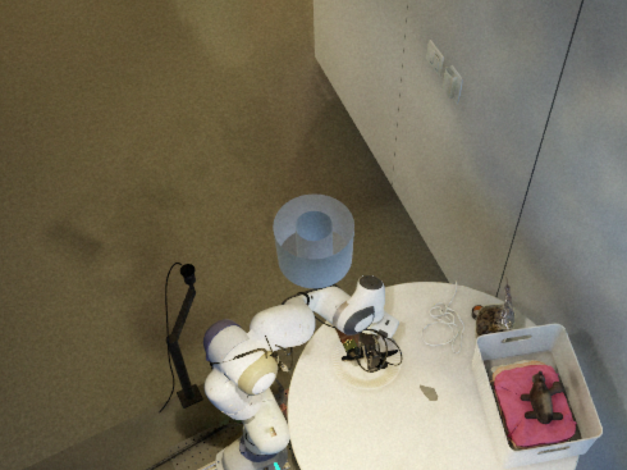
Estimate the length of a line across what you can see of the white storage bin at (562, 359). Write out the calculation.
Actual size ≈ 40.6 cm
Edge pixels: (517, 329), (555, 459)
Size in the image = √((555 − 517)² + (459 − 329)²) = 135 px
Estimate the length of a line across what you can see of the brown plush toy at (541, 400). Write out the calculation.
Actual size ≈ 15.8 cm
Edge pixels: (541, 370), (541, 422)
Size in the image = 422 − 370 = 52 px
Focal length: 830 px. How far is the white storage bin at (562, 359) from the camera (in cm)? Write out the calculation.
Distance = focal length × actual size ÷ size in the image = 830 × 40.6 ÷ 135 = 249.6 cm
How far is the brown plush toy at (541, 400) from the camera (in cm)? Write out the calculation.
Distance = focal length × actual size ÷ size in the image = 830 × 15.8 ÷ 52 = 252.2 cm
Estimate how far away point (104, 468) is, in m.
2.629
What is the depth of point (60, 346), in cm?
384.8
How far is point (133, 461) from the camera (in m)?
2.647
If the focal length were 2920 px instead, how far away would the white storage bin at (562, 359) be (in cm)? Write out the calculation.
Distance = focal length × actual size ÷ size in the image = 2920 × 40.6 ÷ 135 = 878.2 cm
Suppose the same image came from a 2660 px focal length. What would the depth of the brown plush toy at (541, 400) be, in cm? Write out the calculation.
Distance = focal length × actual size ÷ size in the image = 2660 × 15.8 ÷ 52 = 808.2 cm
